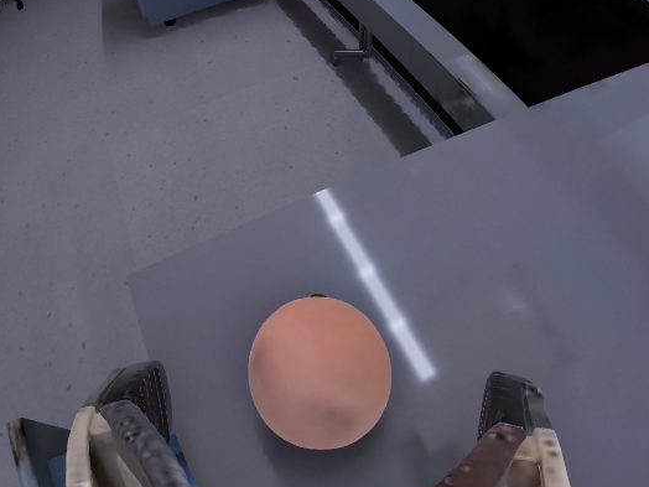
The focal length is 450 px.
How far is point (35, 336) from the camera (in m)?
1.04
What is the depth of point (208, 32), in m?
1.79
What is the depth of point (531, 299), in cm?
21.0
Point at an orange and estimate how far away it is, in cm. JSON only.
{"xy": [338, 386], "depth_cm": 13.6}
